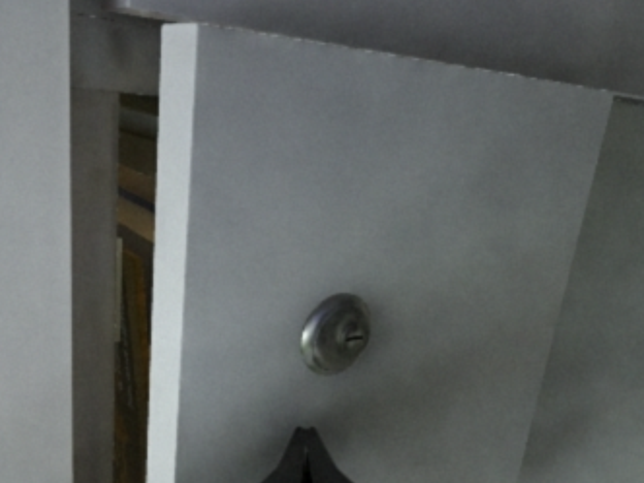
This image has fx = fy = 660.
Would you say point column 12, row 313 or point column 334, row 452 is farther from the camera? Reply in plain English. Point column 334, row 452 is farther.
For the log: distance between point column 573, row 63 and point column 115, row 160? Reply in plain English. It's about 18.9cm.
Of the two, point column 115, row 160 and point column 573, row 63, which is closest to the camera? Reply in plain English. Looks like point column 115, row 160.
What's the camera depth reading for point column 262, row 152? Reply in plain English. Roughly 15.8cm from the viewpoint.
depth of point column 218, row 264
Reply in plain English. About 15.8cm.
So how far away from us is point column 425, row 216 in this picture? Reply in plain English. I'd estimate 19.6cm.
How far is point column 12, row 313 to point column 262, row 152? Reply in plain English. Straight line: 7.9cm.
What is the true 3D distance from point column 218, row 264 to point column 425, row 216? Reply in plain English. It comes to 6.8cm.
